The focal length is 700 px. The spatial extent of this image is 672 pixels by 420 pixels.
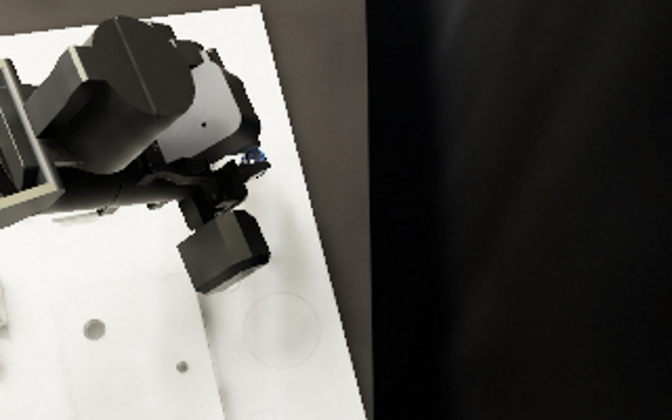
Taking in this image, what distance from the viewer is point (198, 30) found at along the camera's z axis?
0.64 meters

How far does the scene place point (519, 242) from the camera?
111.2 centimetres

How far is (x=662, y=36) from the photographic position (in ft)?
2.62

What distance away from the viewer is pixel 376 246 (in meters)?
1.51

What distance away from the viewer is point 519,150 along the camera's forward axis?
3.749 ft

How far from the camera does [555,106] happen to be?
1.04 metres

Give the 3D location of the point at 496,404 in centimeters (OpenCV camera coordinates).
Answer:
(26.9, 32.7, 115.0)

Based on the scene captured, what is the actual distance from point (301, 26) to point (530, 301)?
1.956 feet

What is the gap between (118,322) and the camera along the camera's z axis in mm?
536

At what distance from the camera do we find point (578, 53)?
3.232ft

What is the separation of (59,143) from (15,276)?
23.2cm

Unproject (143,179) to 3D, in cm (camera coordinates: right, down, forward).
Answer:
(-11.6, -1.8, 42.4)

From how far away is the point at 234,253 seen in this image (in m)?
0.45

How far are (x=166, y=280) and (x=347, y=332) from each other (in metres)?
0.16

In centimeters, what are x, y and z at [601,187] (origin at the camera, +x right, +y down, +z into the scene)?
(33.7, -2.6, 89.5)
